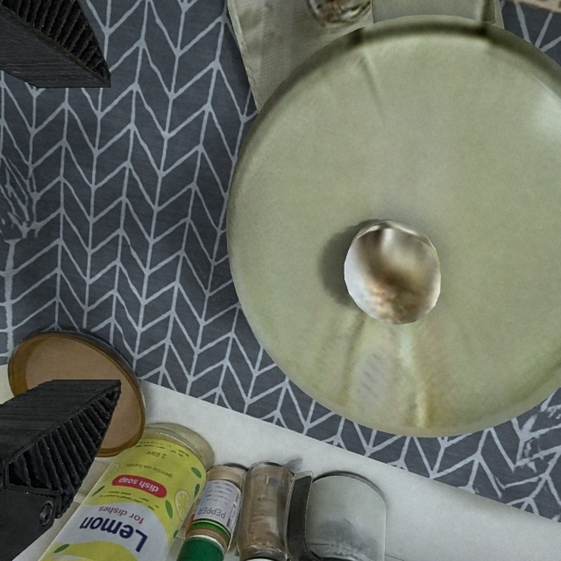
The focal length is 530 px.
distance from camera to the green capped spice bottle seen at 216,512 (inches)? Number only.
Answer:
18.4
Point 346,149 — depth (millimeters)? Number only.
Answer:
163
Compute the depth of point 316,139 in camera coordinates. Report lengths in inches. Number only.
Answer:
6.5
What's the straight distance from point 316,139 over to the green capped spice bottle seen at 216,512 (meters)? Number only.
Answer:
0.397
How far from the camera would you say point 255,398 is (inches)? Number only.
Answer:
18.5
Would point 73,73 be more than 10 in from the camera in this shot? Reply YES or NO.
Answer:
NO
